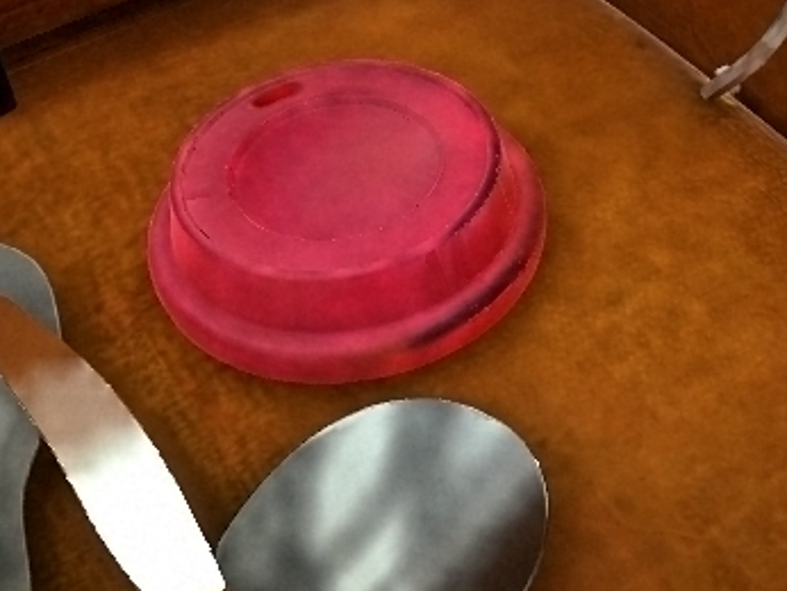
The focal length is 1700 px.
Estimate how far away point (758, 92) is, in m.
0.48
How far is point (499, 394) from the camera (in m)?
0.38
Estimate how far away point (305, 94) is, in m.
0.42
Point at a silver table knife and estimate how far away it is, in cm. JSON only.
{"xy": [148, 492], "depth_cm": 34.8}
